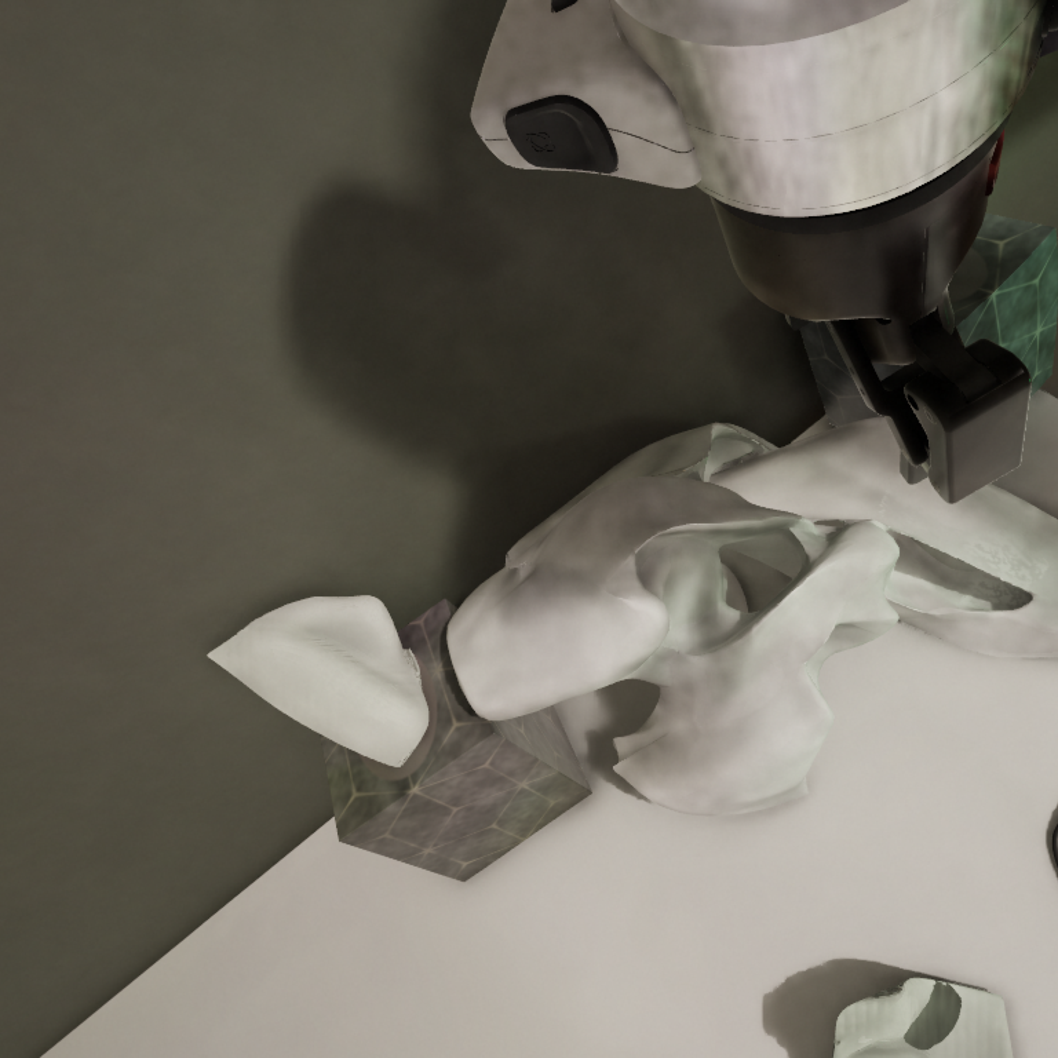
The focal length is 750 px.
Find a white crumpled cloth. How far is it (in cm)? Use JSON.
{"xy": [599, 597], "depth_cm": 32.9}
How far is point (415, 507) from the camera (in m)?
0.468
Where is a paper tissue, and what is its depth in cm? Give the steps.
Position in the image: (342, 649)
Edge pixels: (266, 613), (428, 720)
Apparent size = sqrt((428 - 266)^2 + (720 - 613)^2) = 194 px
True size ≈ 11.6 cm
Distance = focal length * true size / apparent size = 750 * 11.6 / 194 = 44.8 cm
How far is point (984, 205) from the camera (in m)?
0.201
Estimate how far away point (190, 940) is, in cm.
58.9
